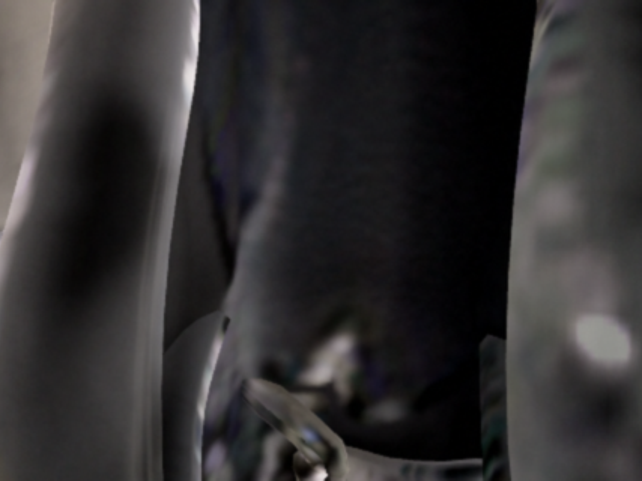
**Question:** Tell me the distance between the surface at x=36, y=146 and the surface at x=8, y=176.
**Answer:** Approx. 214 mm

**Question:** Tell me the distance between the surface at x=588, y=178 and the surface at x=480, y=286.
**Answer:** Approx. 117 mm

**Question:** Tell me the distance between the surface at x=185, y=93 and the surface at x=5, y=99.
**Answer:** Approx. 205 mm

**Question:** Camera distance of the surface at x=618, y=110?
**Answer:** Approx. 77 mm

